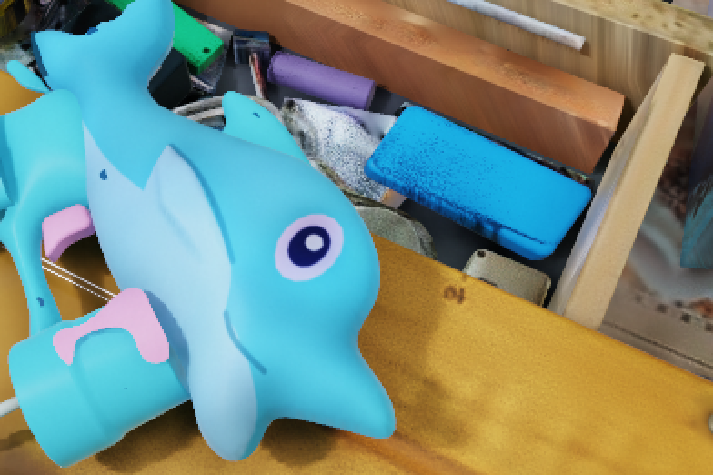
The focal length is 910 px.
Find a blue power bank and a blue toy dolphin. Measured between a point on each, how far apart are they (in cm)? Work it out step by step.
Blue power bank: pixel (455, 179), depth ≈ 45.2 cm
Blue toy dolphin: pixel (246, 261), depth ≈ 27.2 cm
Offset across the image ≈ 10.8 cm
Depth offset = 45.2 − 27.2 = 18.0 cm
Distance = √(offset across the image² + depth offset²) = √(10.8² + 18.0²) = 21.0 cm
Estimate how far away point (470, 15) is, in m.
0.449
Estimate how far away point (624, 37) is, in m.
0.407
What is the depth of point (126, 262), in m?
0.291
